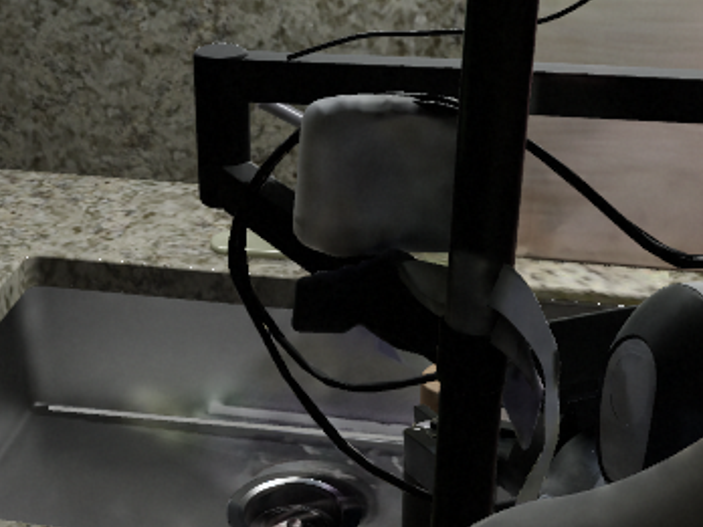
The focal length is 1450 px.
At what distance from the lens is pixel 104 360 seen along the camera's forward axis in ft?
4.446

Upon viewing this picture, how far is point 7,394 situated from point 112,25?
365mm

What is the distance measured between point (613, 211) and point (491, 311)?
0.067m

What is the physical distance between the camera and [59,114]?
1.431 metres

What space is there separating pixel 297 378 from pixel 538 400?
66.3cm

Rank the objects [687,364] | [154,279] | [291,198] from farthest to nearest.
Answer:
[154,279], [291,198], [687,364]

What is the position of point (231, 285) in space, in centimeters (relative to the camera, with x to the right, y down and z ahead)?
(-10.6, 2.0, 127.5)

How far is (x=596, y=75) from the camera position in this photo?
0.753m

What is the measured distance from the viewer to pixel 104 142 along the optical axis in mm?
1436

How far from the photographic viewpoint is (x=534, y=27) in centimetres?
56.4

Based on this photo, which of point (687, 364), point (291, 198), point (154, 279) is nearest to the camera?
point (687, 364)

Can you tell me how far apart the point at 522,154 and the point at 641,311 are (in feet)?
0.425

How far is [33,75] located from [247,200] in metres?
0.756

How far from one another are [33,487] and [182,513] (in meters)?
0.139

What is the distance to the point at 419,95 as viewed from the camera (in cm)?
66.6

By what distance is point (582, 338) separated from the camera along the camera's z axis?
2.537ft

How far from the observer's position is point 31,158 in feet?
4.789

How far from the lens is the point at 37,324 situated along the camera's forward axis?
1.349 m

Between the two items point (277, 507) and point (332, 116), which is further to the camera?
point (277, 507)

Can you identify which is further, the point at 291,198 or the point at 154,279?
the point at 154,279

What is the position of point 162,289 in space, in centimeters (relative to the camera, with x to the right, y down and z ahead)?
(-16.9, 2.3, 129.0)

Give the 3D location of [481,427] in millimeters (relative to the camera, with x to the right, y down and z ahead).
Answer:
(57, 72, 640)
